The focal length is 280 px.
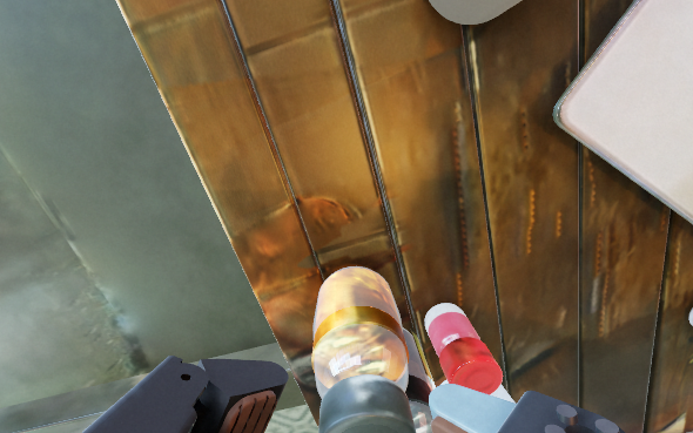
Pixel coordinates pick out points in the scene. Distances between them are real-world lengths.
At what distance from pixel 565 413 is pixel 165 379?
0.307 feet

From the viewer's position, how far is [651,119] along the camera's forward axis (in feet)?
0.414

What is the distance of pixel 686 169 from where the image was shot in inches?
5.28

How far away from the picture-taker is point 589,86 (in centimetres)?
12.1

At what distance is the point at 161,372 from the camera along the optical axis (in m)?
0.068

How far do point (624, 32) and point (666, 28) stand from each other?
0.055ft

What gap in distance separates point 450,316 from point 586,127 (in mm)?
113

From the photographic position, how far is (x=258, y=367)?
0.088 metres

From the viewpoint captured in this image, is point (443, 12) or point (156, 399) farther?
point (443, 12)

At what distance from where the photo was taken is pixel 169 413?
0.059 metres

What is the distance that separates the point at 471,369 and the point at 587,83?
0.135 metres

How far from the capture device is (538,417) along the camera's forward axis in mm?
66

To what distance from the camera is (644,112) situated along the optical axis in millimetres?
125

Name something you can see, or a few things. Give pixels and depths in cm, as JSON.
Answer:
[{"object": "red capped pink bottle", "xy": [441, 323], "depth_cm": 15.9}, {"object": "orange syrup bottle", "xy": [358, 298], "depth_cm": 13.0}]

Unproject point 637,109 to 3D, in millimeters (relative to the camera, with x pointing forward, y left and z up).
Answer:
(125, -126, 46)

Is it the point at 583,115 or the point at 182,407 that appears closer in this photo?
the point at 182,407

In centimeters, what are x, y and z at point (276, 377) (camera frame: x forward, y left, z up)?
(8.7, 2.2, -5.1)

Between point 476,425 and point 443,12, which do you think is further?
point 443,12
